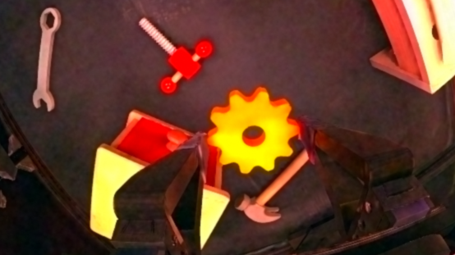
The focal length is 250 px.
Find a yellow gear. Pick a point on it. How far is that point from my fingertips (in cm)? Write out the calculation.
Where the fingertips would meet: pixel (252, 129), depth: about 15.3 cm
Yellow gear: pixel (275, 122), depth: about 13.9 cm
Ahead = object depth - fingertip depth = 13.9 - 15.3 = -1.4 cm
Right of the fingertips: about 1.3 cm
Down from the fingertips: about -0.5 cm
Distance = sqrt(ahead^2 + right^2 + down^2) = sqrt((-1.4)^2 + 1.3^2 + (-0.5)^2) = 2.0 cm
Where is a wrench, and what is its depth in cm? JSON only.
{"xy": [46, 65], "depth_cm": 27.8}
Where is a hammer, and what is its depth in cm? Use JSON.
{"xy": [257, 205], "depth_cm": 35.6}
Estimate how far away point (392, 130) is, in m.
0.36
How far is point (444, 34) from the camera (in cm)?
16.7
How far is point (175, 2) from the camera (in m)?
0.28
